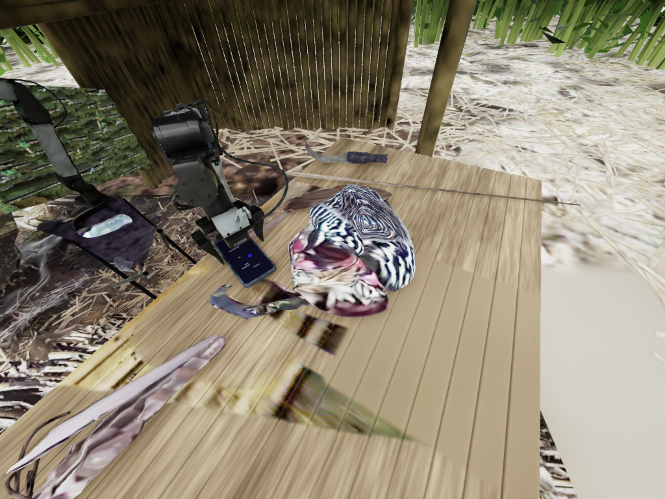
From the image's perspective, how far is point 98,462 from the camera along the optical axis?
0.300 metres

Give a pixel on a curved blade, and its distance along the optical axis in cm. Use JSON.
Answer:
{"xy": [369, 158], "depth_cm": 81.3}

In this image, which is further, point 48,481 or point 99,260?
point 99,260

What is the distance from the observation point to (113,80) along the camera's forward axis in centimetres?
146.8

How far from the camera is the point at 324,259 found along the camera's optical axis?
45.3 centimetres

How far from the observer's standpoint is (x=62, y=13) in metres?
1.097

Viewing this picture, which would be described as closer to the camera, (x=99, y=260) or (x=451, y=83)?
(x=99, y=260)

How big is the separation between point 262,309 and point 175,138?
12.25 inches

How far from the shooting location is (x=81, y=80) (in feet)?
4.261

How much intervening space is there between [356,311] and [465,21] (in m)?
1.225

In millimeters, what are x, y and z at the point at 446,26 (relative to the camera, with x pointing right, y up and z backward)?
(463, 905, -996)

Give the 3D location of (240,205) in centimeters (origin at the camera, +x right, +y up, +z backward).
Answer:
(-19.4, 9.3, -51.8)

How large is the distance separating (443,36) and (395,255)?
3.700ft

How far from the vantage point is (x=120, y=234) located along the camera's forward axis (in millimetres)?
1003

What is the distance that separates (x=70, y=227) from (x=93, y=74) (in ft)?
3.231

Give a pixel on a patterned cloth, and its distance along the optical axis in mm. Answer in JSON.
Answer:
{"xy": [365, 214], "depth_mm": 455}

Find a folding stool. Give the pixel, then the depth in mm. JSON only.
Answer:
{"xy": [130, 249], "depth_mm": 944}

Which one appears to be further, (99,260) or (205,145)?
(99,260)

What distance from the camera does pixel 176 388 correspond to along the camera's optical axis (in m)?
0.363

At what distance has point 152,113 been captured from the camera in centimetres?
177.0

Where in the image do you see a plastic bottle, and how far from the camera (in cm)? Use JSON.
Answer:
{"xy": [105, 229], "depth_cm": 95.7}
